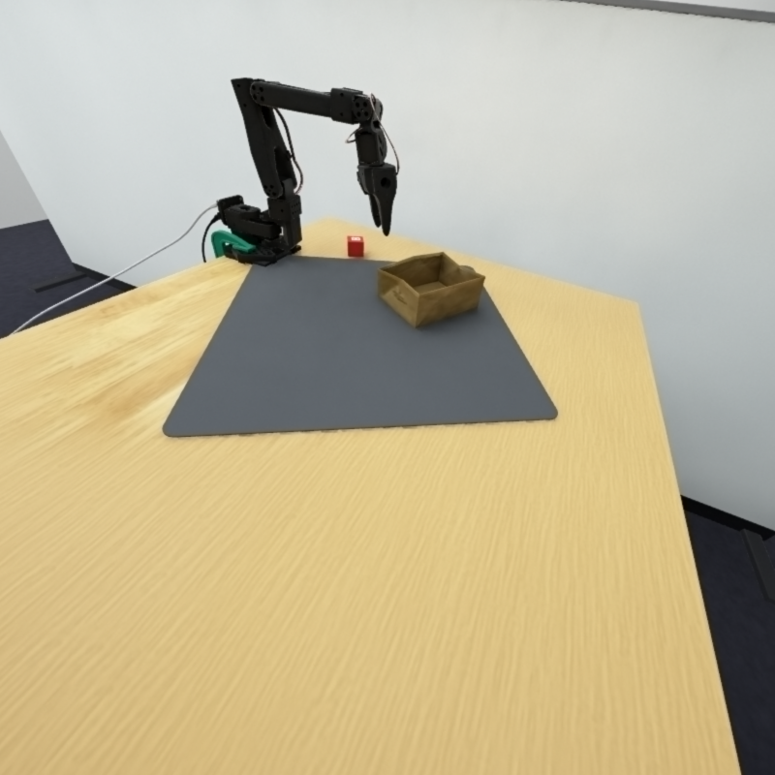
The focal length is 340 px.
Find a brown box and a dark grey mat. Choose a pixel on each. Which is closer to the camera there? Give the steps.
Brown box: at (449, 287), depth ~ 47.1 cm
Dark grey mat: at (299, 347), depth ~ 41.1 cm
Compare the depths: 41.1 < 47.1
Closer: dark grey mat
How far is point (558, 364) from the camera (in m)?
0.460
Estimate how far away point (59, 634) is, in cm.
19.2
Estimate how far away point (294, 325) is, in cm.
44.3
